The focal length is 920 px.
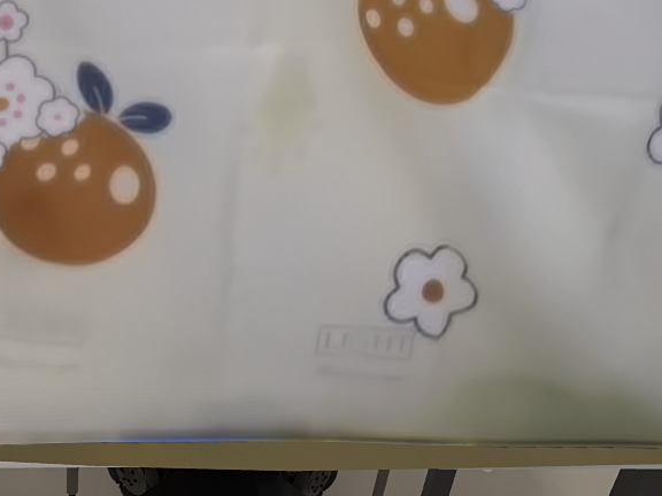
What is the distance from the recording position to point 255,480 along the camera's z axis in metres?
1.651

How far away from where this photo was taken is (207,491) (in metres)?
1.611

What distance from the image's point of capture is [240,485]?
1.637m

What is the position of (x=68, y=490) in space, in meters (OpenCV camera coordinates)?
(-0.445, 0.412, 1.554)

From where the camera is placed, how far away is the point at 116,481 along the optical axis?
5.667 ft

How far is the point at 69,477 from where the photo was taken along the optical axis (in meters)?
1.536

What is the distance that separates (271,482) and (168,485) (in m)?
0.184

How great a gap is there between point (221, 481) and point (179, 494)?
0.079 metres

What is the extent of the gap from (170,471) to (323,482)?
29.2 cm

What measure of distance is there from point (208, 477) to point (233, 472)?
4.7cm

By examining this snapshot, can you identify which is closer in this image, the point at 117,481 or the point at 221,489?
the point at 221,489

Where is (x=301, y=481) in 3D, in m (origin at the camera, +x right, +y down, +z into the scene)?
(-0.054, 0.428, 1.681)

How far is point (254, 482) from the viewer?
1646 millimetres

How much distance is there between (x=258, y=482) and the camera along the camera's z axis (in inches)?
64.86

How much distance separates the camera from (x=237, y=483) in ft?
5.373

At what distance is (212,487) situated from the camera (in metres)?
1.622

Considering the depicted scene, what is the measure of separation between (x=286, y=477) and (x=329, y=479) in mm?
93

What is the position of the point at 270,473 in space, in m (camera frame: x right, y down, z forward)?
(-0.110, 0.411, 1.671)

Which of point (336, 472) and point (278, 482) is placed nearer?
point (278, 482)

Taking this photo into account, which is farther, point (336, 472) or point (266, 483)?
point (336, 472)

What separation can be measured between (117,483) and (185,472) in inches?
6.70
